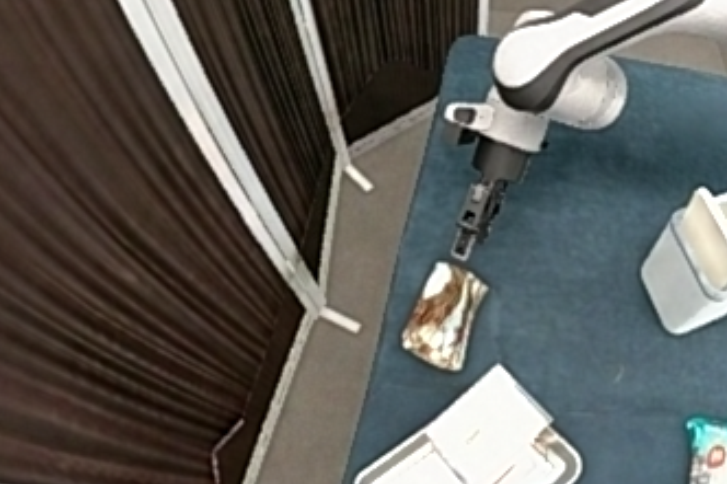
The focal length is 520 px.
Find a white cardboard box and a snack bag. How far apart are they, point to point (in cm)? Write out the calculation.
White cardboard box: at (463, 428), depth: about 48.9 cm
Snack bag: at (443, 344), depth: about 70.0 cm
Offset across the image: about 2.9 cm
Depth offset = 70.0 - 48.9 = 21.1 cm
Distance = sqrt(offset across the image^2 + depth offset^2) = sqrt(2.9^2 + 21.1^2) = 21.3 cm
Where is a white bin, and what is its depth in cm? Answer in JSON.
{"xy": [697, 244], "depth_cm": 62.1}
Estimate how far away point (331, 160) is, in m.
1.660
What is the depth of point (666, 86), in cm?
100.1
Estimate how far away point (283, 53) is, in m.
1.164
